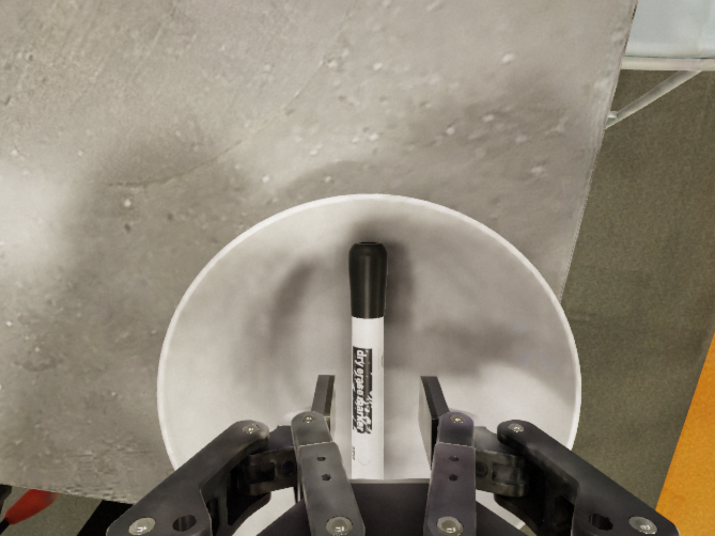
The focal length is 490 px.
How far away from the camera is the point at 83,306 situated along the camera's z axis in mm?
259

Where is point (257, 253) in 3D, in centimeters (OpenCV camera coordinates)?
(-4.5, -0.6, 21.7)

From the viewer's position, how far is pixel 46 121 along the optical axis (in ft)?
0.790

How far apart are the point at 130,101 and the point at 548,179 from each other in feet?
0.691

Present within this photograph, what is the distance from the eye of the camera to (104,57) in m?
0.235

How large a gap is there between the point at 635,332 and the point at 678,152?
0.465 m

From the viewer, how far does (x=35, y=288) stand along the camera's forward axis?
0.258m

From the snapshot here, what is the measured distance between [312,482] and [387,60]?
0.191 m

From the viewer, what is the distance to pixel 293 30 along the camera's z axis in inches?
9.14

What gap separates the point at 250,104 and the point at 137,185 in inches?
2.79

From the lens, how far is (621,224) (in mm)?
1226

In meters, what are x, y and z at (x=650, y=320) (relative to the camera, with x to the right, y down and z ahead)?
(0.766, 0.138, 1.275)

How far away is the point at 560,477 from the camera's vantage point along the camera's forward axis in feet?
0.454

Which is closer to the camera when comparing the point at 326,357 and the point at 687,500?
the point at 326,357

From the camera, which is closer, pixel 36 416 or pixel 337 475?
pixel 337 475

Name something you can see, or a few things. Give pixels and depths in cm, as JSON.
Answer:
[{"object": "marker", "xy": [367, 377], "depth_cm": 23.0}]

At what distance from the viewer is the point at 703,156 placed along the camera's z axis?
3.911ft

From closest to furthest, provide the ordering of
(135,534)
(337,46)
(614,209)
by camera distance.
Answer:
(135,534) < (337,46) < (614,209)
